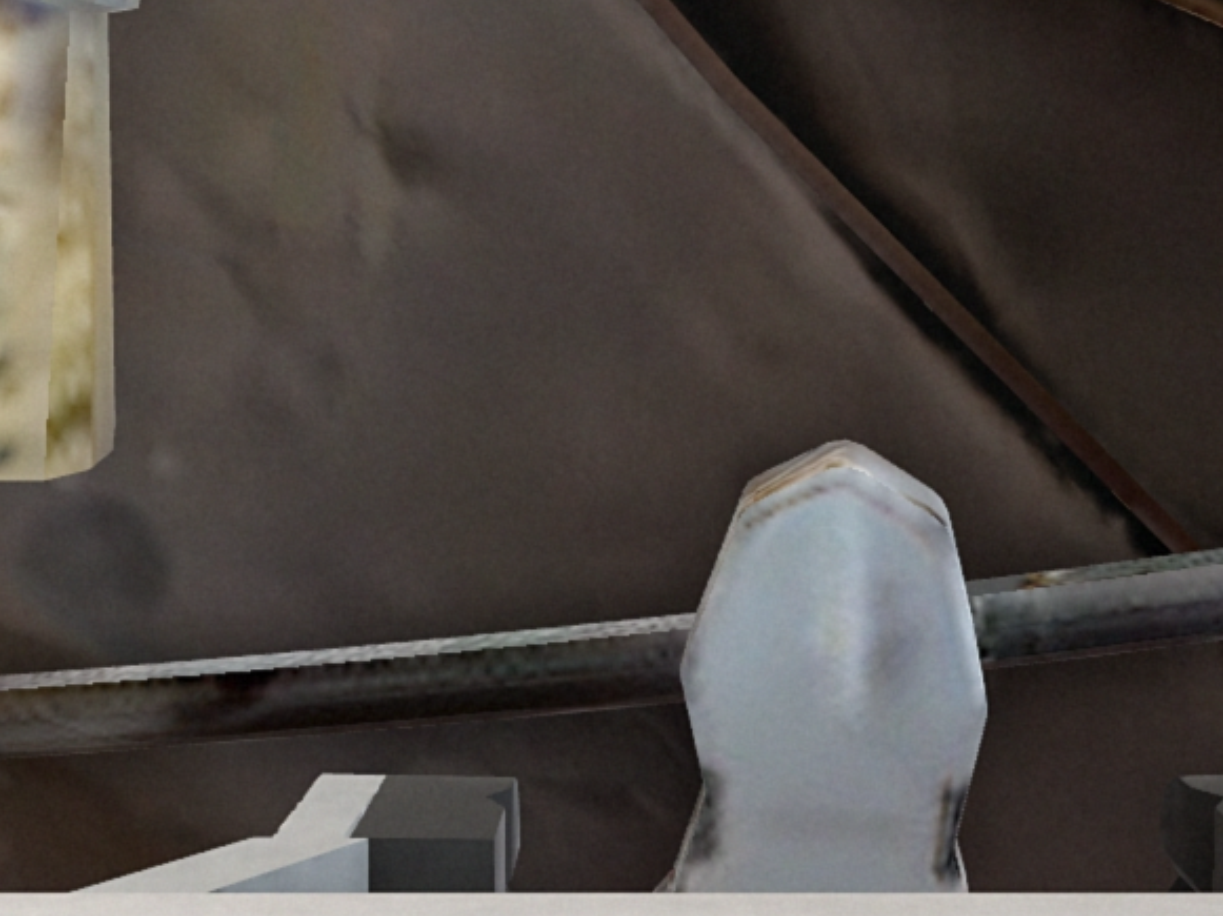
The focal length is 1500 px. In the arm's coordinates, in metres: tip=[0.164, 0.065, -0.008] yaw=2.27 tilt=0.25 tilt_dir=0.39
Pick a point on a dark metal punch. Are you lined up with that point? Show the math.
Dark metal punch: pixel (224, 685)
Spot straight below the gripper: (831, 778)
Offset right in the image ≈ -0.058 m
Offset up in the image ≈ 0.001 m
Image right, in the arm's axes = (cos(yaw), sin(yaw)) = (cos(2.27), sin(2.27)) = (-0.644, 0.765)
Image up, in the arm's axes = (-sin(yaw), cos(yaw)) = (-0.765, -0.644)
Move = offset right * image right + offset up * image up = -0.058 * (-0.644, 0.765) + 0.001 * (-0.765, -0.644) = (0.037, -0.045) m
Target = tip + move = (0.164, 0.065) + (0.037, -0.045) = (0.201, 0.020) m
Length of the move = sqrt(0.037^2 + (-0.045)^2) = 0.058 m
Lined up (within 0.02 m)? 0.058 >= 0.02, so no
